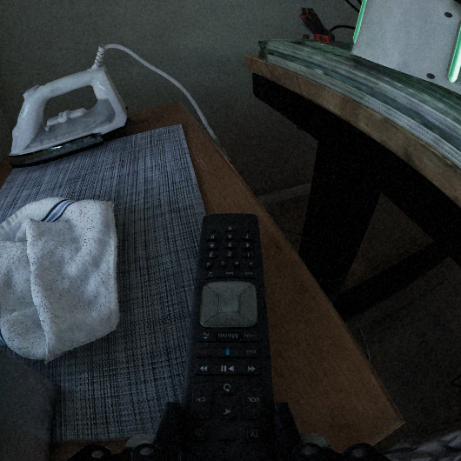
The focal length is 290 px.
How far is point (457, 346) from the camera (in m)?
0.74
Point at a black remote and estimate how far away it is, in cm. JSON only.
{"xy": [234, 393], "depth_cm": 13.3}
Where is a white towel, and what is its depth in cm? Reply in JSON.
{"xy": [40, 261], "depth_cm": 21.5}
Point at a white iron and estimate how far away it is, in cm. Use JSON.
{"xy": [27, 131], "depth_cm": 37.8}
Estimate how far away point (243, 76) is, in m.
0.81
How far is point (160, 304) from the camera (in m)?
0.23
